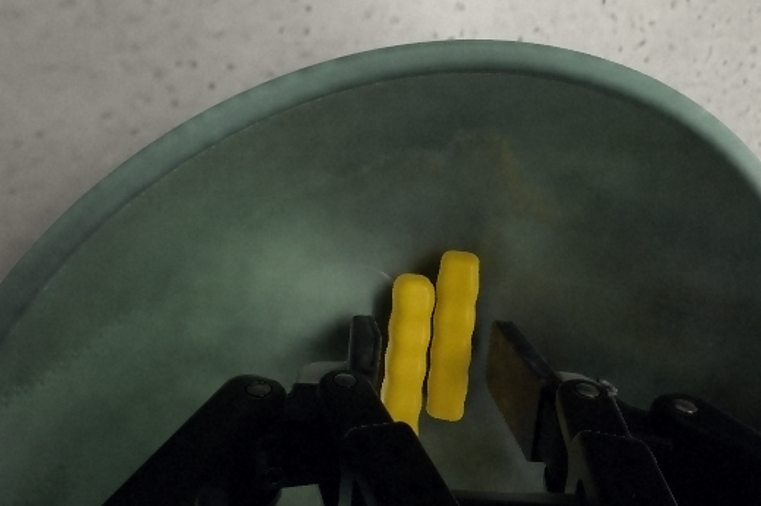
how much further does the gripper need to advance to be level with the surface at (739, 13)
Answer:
Around 4.1 cm
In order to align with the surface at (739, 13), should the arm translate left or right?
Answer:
Right
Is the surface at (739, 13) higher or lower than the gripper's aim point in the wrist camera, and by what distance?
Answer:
Up: 10.1 cm
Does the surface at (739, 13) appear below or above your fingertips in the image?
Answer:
Above
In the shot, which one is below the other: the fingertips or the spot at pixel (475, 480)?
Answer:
The spot at pixel (475, 480)
